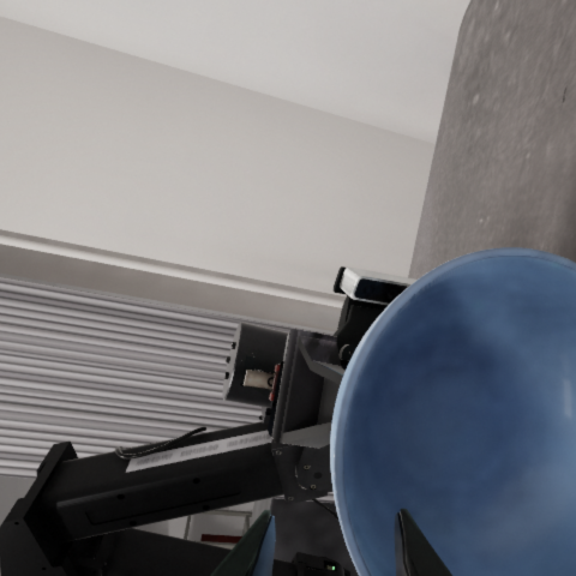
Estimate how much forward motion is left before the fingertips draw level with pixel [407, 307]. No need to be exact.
roughly 7 centimeters
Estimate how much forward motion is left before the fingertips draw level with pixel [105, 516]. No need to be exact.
roughly 21 centimeters
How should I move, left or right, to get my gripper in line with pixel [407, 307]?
right
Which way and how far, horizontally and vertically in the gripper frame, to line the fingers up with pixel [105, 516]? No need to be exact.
20 centimeters to the left and 20 centimeters down
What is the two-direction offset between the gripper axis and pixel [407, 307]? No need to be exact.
2 centimeters to the right and 3 centimeters up
